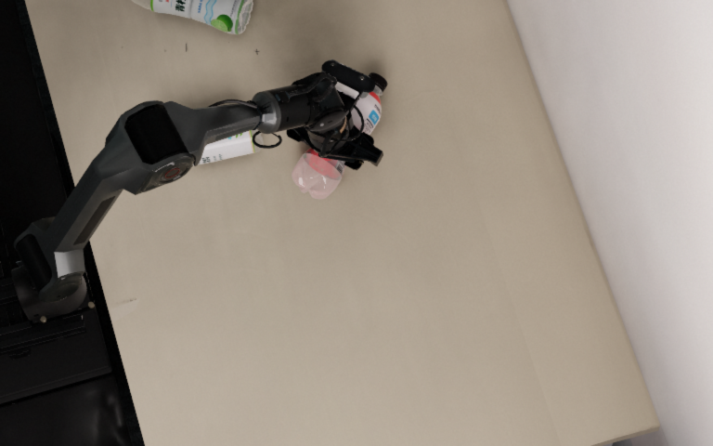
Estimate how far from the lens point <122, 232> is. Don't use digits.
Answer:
three hundred three centimetres
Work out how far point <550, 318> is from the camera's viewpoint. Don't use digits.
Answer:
two hundred ninety-seven centimetres
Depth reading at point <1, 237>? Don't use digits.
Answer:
three hundred eight centimetres
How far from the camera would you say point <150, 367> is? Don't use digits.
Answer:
two hundred ninety-six centimetres
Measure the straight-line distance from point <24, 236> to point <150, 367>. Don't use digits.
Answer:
twenty-seven centimetres
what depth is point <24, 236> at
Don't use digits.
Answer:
two hundred eighty-four centimetres
